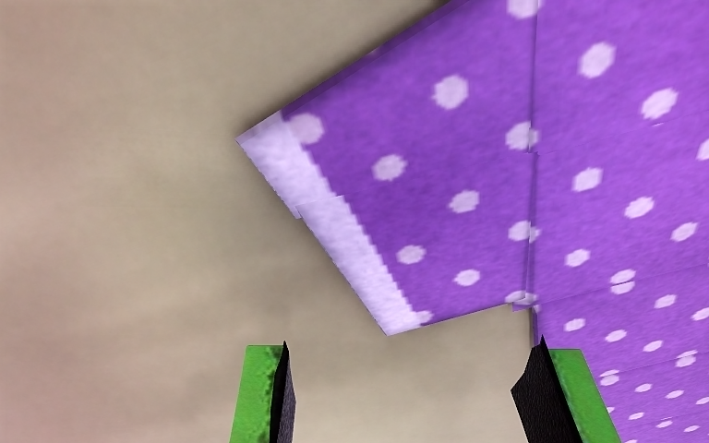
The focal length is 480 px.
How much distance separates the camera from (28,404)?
0.652ft

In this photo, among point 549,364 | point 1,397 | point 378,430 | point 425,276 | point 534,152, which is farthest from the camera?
point 378,430

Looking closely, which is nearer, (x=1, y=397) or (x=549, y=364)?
(x=549, y=364)

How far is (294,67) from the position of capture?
4.43 inches

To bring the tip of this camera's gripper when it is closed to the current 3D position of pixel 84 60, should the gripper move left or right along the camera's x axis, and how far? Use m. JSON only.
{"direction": "left", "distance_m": 0.071}

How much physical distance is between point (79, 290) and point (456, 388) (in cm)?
16.8

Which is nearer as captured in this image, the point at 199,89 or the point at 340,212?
the point at 199,89

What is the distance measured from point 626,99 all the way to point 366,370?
145 mm

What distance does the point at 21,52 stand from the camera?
0.338ft

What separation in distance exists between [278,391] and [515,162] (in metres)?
0.087

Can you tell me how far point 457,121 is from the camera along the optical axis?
0.122 m

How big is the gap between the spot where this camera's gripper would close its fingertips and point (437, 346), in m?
0.100

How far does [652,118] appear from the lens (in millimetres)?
129

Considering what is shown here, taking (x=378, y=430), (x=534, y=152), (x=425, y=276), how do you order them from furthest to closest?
(x=378, y=430) → (x=425, y=276) → (x=534, y=152)

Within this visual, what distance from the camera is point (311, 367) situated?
205 mm

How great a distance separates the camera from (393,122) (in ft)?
0.393

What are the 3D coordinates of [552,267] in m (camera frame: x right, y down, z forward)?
(0.069, 0.016, 0.168)

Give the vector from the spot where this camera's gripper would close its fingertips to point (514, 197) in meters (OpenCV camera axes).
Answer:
(0.035, -0.039, 0.033)

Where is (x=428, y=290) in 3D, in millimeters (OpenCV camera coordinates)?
(26, 24, 169)

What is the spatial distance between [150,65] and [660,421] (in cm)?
32.2

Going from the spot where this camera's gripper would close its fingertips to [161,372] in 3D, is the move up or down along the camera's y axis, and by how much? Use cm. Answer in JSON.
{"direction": "down", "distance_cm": 2.9}

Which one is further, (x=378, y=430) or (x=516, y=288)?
(x=378, y=430)

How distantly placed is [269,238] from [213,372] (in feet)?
0.266

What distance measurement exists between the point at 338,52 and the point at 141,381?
0.519 feet

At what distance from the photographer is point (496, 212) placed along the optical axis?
14.6 centimetres

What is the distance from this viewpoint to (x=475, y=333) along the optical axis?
20.1 cm

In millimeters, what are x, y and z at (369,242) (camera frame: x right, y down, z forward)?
(5, 6, 149)
